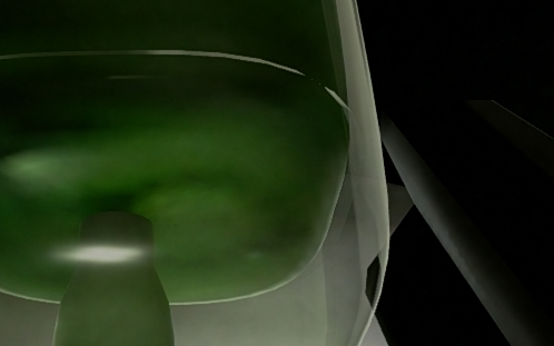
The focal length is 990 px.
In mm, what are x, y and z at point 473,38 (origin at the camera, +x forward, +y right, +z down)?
(257, 49, -34)

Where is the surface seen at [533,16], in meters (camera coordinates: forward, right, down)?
(0.247, 0.061, -0.038)

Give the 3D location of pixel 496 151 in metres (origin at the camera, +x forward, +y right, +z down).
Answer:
(0.092, 0.020, -0.002)

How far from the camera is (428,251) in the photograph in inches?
3.96

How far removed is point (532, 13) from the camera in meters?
0.247

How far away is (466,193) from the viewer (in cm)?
8.1

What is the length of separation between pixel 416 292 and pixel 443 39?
16.9 cm

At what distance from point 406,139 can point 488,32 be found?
0.550 feet

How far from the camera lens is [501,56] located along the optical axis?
0.861 feet

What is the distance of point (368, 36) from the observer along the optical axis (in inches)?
10.24

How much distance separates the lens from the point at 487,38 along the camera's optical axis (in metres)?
0.257

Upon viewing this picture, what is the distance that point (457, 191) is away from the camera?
81 mm

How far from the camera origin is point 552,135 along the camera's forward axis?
0.293 m

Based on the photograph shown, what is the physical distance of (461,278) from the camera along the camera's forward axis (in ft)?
0.302
